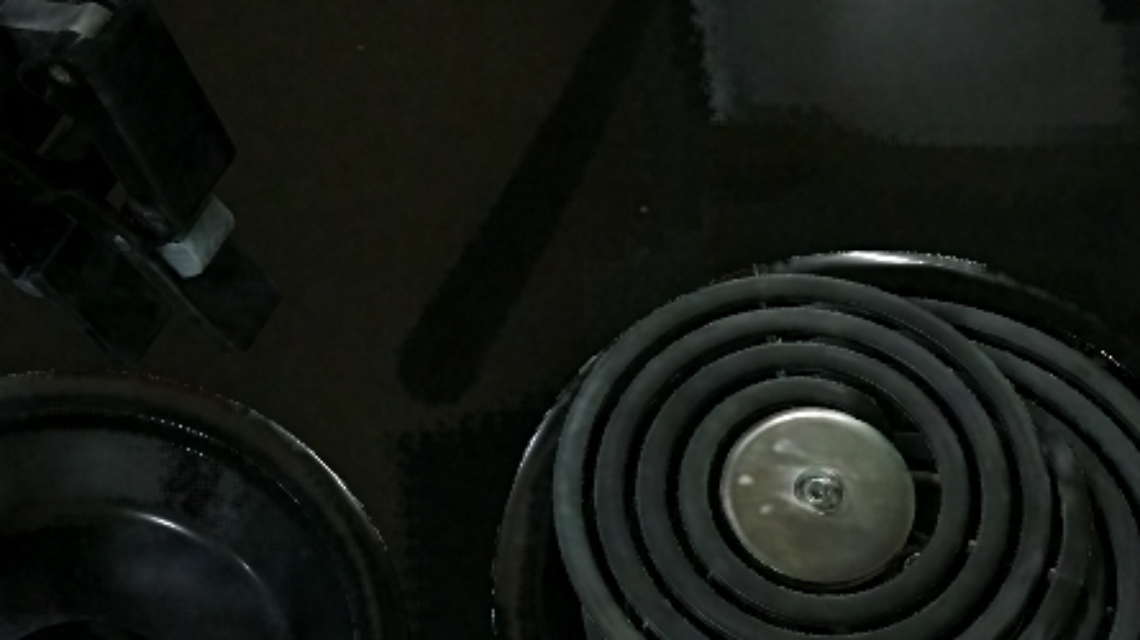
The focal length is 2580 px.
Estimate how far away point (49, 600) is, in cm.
71.6
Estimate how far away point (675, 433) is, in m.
0.71
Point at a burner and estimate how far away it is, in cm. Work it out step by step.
Position in the image: (798, 469)
Opposite edges: (553, 495), (1088, 495)
Apparent size = 1088 - 553 = 535 px
Real size ~ 14.8 cm
Depth = focal length * real size / apparent size = 2580 * 14.8 / 535 = 71.4 cm
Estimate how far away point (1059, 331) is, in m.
0.77
